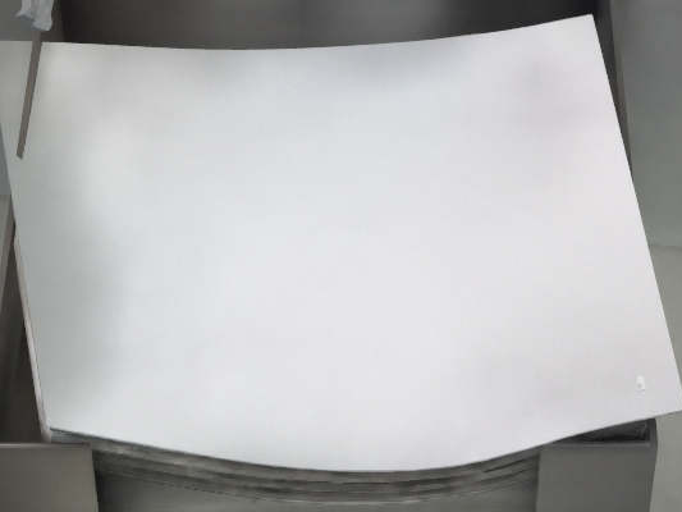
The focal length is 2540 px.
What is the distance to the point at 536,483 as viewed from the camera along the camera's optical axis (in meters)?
0.53

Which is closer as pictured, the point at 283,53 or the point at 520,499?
the point at 520,499

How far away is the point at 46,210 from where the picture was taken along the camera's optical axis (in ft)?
1.84

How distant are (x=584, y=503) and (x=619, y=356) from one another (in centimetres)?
3.3

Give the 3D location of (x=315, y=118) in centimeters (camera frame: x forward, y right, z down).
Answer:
(59.1, -0.6, -3.2)

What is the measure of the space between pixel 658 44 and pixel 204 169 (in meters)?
0.14

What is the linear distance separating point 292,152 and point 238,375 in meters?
0.07

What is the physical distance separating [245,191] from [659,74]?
0.14 meters

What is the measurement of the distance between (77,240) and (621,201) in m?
0.12

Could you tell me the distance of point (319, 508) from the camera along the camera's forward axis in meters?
0.54

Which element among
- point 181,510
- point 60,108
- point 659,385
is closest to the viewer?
point 659,385

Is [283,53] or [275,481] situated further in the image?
[283,53]

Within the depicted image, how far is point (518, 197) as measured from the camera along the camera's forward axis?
1.838ft

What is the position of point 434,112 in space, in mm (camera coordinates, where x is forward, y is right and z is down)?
(587, 22, -33)

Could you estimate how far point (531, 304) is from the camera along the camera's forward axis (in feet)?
1.76

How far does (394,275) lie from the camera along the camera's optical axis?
0.55 m

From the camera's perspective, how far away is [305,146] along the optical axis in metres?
0.58

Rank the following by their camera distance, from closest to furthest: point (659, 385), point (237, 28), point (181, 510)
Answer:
1. point (659, 385)
2. point (181, 510)
3. point (237, 28)

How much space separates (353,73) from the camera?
0.60 meters

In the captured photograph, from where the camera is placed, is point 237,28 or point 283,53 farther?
point 237,28

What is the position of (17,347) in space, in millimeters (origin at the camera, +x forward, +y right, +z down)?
(567, -72, 20)

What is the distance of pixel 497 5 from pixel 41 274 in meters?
0.16

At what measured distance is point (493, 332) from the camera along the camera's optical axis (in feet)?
1.75
